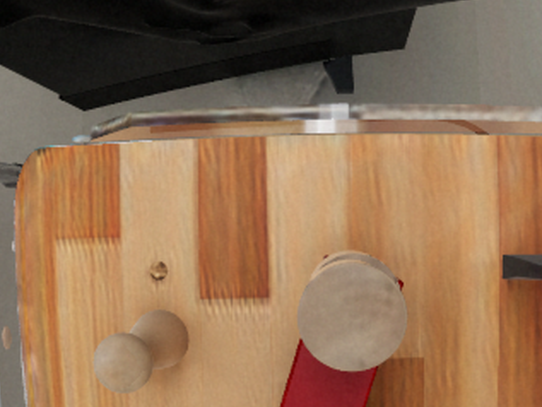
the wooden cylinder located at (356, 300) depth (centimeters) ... 16.7
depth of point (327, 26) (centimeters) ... 66.9
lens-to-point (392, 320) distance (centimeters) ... 16.6
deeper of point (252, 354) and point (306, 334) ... point (252, 354)
